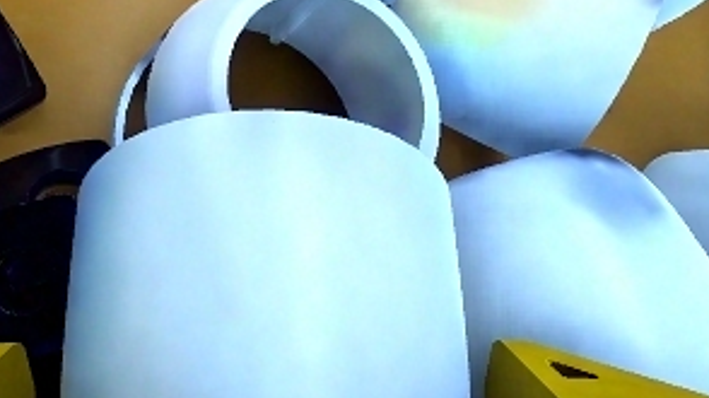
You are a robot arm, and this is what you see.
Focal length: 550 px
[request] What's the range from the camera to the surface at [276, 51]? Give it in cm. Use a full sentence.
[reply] The estimated depth of the surface at [276, 51] from the camera is 14.3 centimetres.
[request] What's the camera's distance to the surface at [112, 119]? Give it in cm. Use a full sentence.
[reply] The distance between the lens and the surface at [112, 119] is 11.9 centimetres.
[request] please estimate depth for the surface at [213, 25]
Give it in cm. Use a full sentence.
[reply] The distance between the lens and the surface at [213, 25] is 8.8 centimetres.
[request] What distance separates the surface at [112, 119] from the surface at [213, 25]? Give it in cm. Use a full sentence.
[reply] A straight line from the surface at [112, 119] to the surface at [213, 25] would be 4.7 centimetres long.
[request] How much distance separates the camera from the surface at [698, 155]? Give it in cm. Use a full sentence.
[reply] From the lens, the surface at [698, 155] is about 20.3 centimetres away.
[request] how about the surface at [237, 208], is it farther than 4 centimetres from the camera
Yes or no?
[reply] yes
